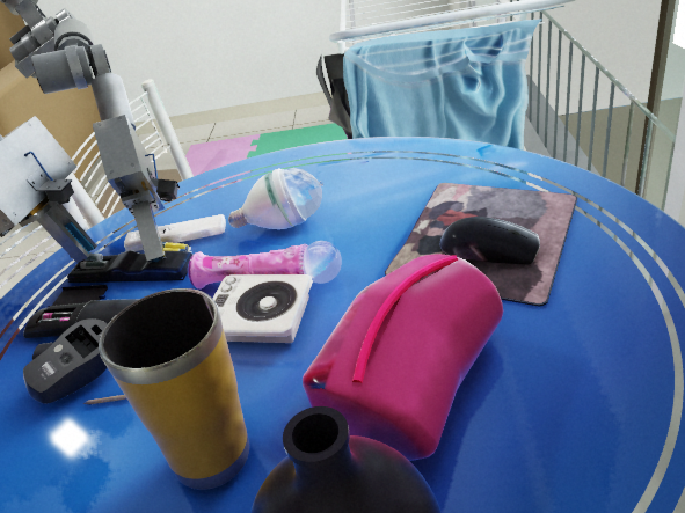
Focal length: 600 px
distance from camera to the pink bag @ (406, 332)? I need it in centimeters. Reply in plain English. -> Relative to the camera, the pink bag @ (406, 332) sits at a depth of 50.1 cm.
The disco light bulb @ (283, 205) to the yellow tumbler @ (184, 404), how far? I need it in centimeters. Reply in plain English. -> Straight-line distance, the disco light bulb @ (283, 205) to the yellow tumbler @ (184, 404): 38.9 cm.
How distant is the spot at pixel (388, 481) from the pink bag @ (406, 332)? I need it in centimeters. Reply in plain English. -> In the real scene, the pink bag @ (406, 332) and the spot at pixel (388, 481) are separated by 15.9 cm, point to point.
